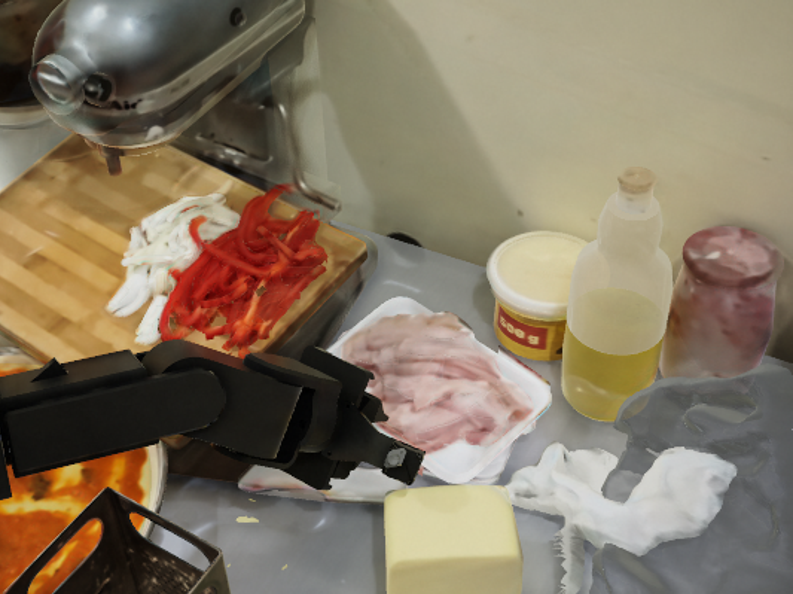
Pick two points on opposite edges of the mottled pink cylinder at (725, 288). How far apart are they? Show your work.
True size ≈ 13.0 cm
Opposite edges: (710, 376), (736, 227)
Size in the image = √((736 − 710)² + (376 − 227)²) = 151 px
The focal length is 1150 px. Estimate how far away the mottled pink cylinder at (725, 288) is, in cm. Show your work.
Distance = focal length × true size / size in the image = 1150 × 13.0 / 151 = 99.0 cm
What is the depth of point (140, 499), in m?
0.95
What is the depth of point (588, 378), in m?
0.99
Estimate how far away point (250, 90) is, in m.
1.02
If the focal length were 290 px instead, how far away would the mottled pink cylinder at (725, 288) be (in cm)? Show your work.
Distance = focal length × true size / size in the image = 290 × 13.0 / 151 = 25.0 cm
